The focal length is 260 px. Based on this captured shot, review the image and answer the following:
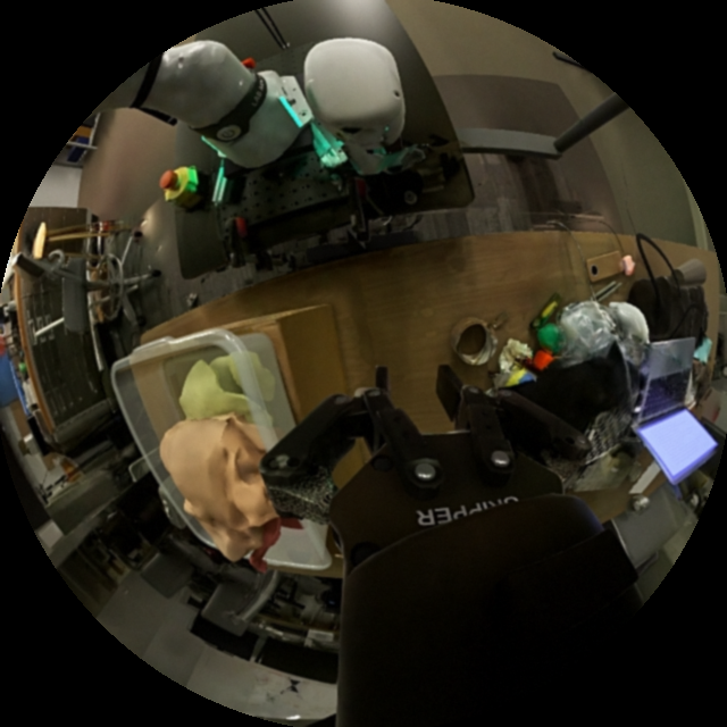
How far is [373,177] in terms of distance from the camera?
1.156 feet

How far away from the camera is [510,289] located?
468 millimetres

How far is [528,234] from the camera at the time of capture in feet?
1.394

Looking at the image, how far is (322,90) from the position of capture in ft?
0.513

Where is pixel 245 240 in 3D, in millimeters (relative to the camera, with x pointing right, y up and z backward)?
(-223, 234, -410)

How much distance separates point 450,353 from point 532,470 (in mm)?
477

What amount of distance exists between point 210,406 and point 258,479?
98mm

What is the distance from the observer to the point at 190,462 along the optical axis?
0.211 metres

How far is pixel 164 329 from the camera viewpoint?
60.0 cm

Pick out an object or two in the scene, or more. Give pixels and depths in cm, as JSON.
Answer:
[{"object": "tan rounded bar", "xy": [593, 267], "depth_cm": 40.4}, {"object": "laptop", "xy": [651, 382], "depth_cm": 35.5}, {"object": "crumpled plastic wrap", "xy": [578, 331], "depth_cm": 40.1}]

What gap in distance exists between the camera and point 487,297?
18.94 inches

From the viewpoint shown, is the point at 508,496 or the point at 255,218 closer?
the point at 508,496

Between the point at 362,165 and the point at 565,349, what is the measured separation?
0.548m

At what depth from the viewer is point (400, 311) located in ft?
1.688

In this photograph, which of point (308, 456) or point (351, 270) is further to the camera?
point (351, 270)

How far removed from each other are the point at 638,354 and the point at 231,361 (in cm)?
86.1

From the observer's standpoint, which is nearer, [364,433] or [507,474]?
[507,474]

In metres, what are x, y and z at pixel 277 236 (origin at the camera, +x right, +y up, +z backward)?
(-0.154, 0.228, -0.403)
